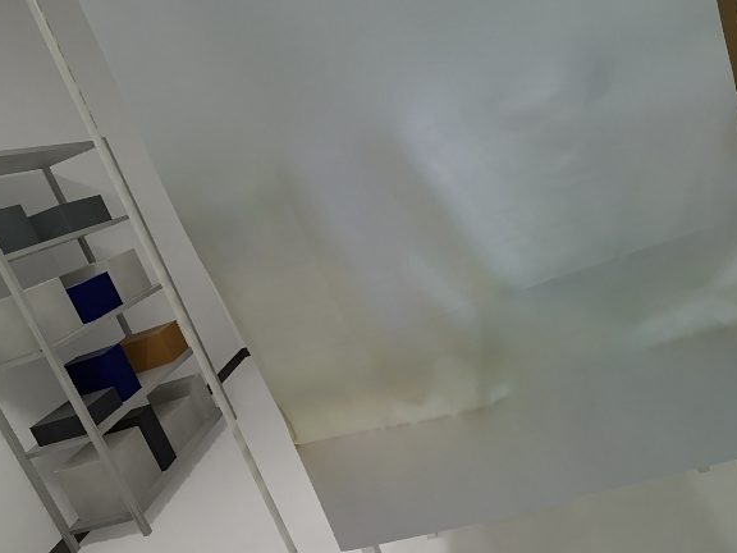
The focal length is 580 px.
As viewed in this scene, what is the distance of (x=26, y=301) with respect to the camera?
2.455 meters

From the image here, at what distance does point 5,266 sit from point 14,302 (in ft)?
0.595

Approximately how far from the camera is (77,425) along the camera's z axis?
263.5 centimetres

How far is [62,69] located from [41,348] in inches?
71.72

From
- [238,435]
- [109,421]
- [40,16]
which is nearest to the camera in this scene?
[40,16]

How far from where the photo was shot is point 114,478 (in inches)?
103.34

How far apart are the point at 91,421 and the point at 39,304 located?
557 millimetres

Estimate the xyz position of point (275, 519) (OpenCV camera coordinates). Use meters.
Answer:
(-0.189, 0.497, 1.206)

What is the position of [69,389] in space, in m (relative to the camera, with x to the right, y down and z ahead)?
(-1.257, 0.478, 2.527)

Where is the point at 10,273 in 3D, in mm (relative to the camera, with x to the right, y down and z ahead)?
(-1438, -13, 2427)

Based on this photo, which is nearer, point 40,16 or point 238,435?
point 40,16

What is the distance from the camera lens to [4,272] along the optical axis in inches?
94.97

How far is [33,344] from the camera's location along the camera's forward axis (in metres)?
2.560

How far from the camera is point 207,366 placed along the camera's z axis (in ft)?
3.718

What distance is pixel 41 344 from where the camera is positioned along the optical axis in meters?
2.485

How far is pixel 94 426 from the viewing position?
258.4 cm

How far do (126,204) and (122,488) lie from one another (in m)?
2.010

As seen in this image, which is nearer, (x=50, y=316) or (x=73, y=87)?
(x=73, y=87)

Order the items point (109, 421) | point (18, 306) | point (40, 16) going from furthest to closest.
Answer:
point (109, 421), point (18, 306), point (40, 16)

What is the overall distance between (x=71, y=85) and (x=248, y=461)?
759 mm

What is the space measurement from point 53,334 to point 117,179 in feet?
6.135

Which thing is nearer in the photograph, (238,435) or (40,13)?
(40,13)

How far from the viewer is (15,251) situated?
2.503 m
